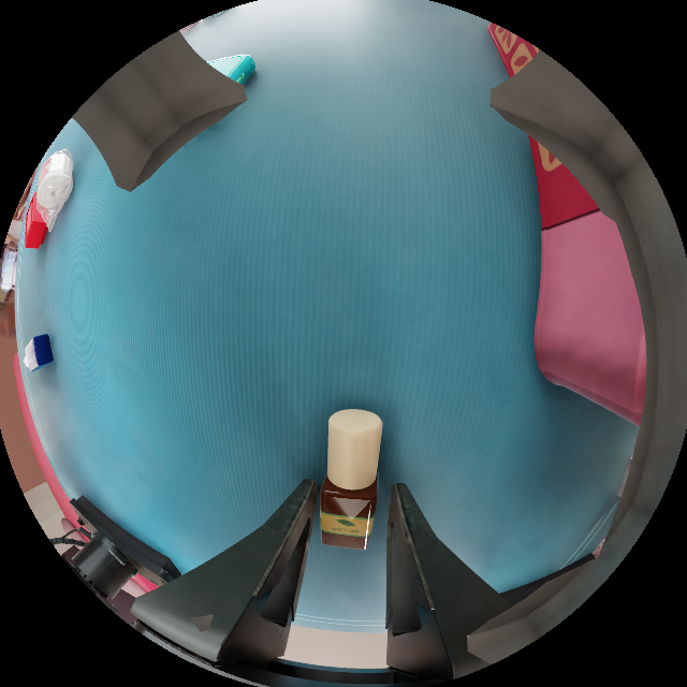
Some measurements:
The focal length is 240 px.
distance from the surface at (x=82, y=384) to the brown bottle at (x=342, y=505) is roughly 0.197 m
distance from the surface at (x=332, y=547) to the surface at (x=455, y=392) is roughly 0.105 m
distance from the surface at (x=395, y=365) to the surface at (x=517, y=308) is roughly 0.051 m
